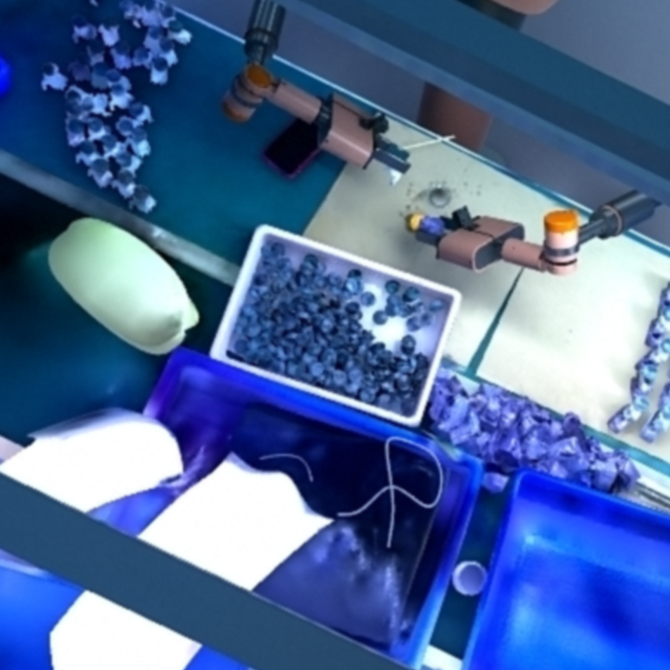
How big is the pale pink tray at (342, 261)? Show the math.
True span ≈ 39.6 cm
Edge pixels: (233, 290), (440, 361)
Span in pixels = √((440 - 233)² + (361 - 290)²) = 219 px
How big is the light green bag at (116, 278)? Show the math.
True span ≈ 27.2 cm
Edge pixels: (62, 233), (184, 334)
Span in pixels = √((184 - 62)² + (334 - 233)²) = 158 px
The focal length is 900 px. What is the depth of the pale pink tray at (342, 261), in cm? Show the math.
Distance = focal length × true span / span in pixels = 900 × 39.6 / 219 = 162.7 cm
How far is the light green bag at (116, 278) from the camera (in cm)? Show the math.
Distance = focal length × true span / span in pixels = 900 × 27.2 / 158 = 154.9 cm
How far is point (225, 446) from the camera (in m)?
1.617
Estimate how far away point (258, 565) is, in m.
1.479
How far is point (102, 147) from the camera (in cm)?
172.5
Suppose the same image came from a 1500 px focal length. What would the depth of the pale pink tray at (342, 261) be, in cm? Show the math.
Distance = focal length × true span / span in pixels = 1500 × 39.6 / 219 = 271.2 cm
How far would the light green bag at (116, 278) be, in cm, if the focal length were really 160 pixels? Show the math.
Distance = focal length × true span / span in pixels = 160 × 27.2 / 158 = 27.5 cm
